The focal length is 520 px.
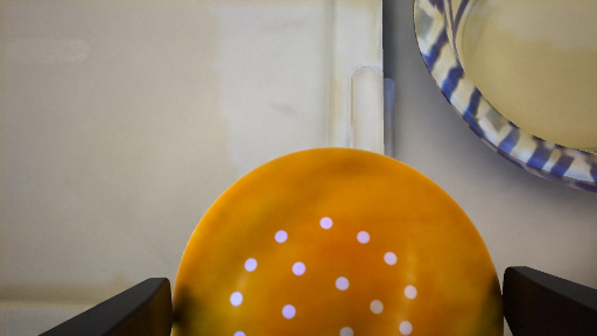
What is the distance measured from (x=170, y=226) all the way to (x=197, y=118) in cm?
5.3

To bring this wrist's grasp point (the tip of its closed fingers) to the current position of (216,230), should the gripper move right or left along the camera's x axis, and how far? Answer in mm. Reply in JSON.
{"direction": "left", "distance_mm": 24}

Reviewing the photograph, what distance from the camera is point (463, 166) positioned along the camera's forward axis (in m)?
0.238

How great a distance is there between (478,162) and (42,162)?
0.201 metres

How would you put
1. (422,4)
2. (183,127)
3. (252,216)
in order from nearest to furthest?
(252,216)
(422,4)
(183,127)

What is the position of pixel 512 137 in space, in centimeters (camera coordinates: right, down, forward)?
(8.1, -1.2, 19.9)

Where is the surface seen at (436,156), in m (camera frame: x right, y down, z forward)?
(0.063, -0.005, 0.240)

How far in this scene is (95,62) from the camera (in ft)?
0.852

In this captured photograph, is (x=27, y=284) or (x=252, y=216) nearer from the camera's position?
(x=252, y=216)

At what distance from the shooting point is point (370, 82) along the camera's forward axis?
0.243 m

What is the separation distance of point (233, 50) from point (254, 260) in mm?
172

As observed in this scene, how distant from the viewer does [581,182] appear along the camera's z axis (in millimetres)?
197

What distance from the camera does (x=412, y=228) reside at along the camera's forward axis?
0.106 meters

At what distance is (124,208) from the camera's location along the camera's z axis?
23.5 cm

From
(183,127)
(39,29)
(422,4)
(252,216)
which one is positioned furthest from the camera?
(39,29)

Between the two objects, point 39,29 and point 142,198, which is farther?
point 39,29

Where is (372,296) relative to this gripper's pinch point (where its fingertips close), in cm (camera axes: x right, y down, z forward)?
(0.8, -0.3, -1.1)

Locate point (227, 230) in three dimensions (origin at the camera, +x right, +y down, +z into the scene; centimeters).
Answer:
(-1.5, 1.3, 10.9)

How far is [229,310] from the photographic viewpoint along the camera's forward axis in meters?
0.102

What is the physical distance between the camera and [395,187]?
11.1 centimetres

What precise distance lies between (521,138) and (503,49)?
0.236 feet

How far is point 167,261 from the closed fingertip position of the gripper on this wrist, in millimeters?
132

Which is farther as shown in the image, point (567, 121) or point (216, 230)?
point (567, 121)

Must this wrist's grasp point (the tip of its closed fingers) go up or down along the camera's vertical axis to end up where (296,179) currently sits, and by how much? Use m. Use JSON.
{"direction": "up", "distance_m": 0.025}

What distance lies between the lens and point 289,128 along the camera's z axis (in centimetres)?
24.2

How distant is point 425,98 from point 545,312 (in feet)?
0.552

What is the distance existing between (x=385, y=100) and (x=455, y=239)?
148 millimetres
